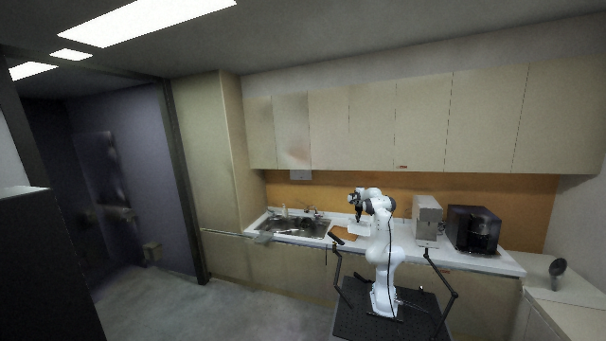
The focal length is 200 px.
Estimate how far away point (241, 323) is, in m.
2.100
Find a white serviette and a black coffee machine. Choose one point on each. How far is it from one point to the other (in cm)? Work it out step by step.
White serviette: at (362, 229), depth: about 192.1 cm
Black coffee machine: at (473, 223), depth: about 161.7 cm
Difference across the image: about 83.9 cm
Depth difference = 192.1 - 161.7 = 30.4 cm
Distance = sqrt(difference across the image^2 + depth difference^2) = sqrt(83.9^2 + 30.4^2) = 89.2 cm
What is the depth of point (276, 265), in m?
2.262
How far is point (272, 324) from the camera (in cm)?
206.8
